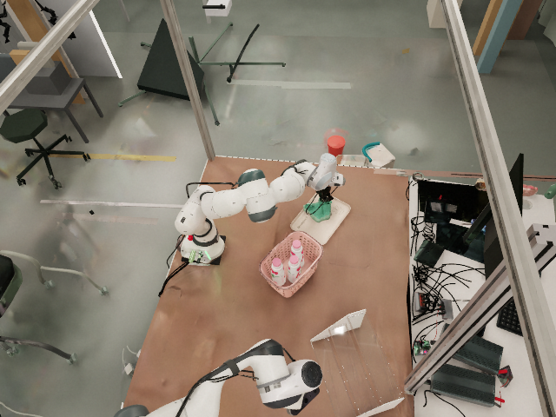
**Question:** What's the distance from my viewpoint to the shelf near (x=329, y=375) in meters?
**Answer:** 1.64 m

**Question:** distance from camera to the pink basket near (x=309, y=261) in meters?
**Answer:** 1.96 m

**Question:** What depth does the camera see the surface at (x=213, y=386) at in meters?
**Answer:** 1.02 m

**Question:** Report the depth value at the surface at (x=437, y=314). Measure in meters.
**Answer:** 1.75 m

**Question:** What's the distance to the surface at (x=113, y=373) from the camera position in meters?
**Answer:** 2.41 m

